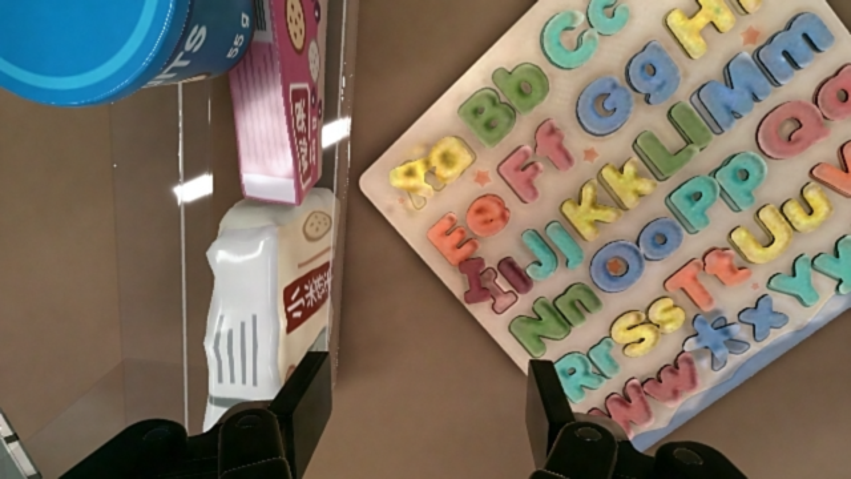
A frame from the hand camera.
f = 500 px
**How much up or down, in gripper terms, separates the jaws' aim from the yellow puzzle letter at (x=414, y=176) (cm)? A rough figure will do. Write numbers in words.**
five centimetres up

**How should I move — left/right, up/down — so the gripper aims at the pink snack package at (x=283, y=36) (cm)? A rough figure will do. Write numbers in words.**
eight centimetres to the left and twelve centimetres up

**Which of the two, the point at (x=104, y=127) or the pinkish-red puzzle letter at (x=672, y=382), is closer to the fingers of the gripper?**
the pinkish-red puzzle letter at (x=672, y=382)

**What lateral offset separates the yellow puzzle letter at (x=414, y=176) from the gripper's fingertips (cm)? A rough figure will do. Write numbers in words.**
two centimetres to the left

